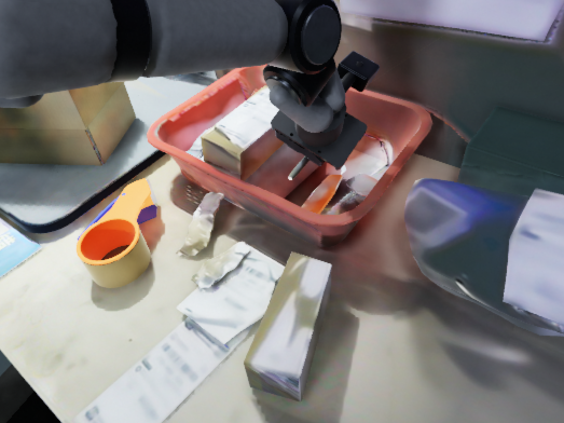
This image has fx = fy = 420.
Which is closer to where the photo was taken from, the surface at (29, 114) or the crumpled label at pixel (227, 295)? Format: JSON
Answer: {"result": "crumpled label at pixel (227, 295)"}
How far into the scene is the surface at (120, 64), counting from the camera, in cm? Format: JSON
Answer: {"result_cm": 22.8}
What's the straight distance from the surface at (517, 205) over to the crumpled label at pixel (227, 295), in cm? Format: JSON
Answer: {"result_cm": 35.0}
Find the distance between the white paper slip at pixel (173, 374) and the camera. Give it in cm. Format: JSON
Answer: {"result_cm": 47.6}
